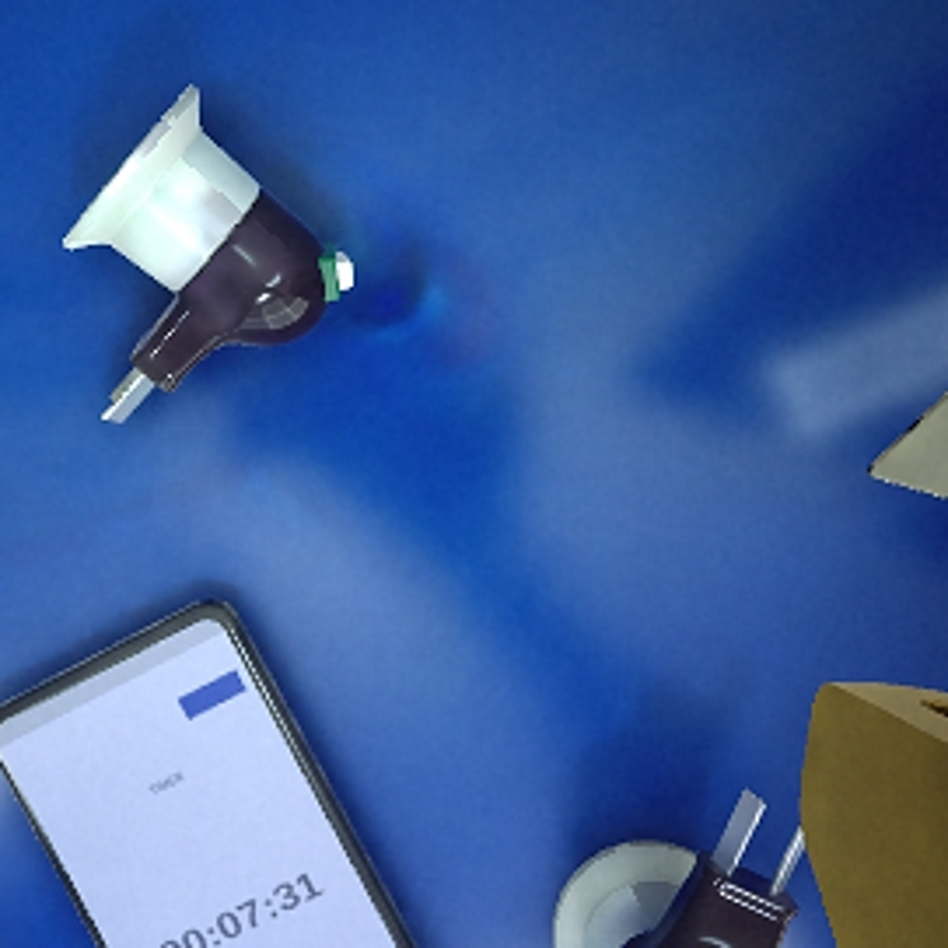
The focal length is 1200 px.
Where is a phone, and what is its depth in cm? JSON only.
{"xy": [166, 806], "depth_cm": 31.0}
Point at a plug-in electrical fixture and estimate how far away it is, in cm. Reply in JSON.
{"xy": [211, 264], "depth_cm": 27.6}
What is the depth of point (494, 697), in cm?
31.3
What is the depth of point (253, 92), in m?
0.31
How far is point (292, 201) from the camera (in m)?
0.31
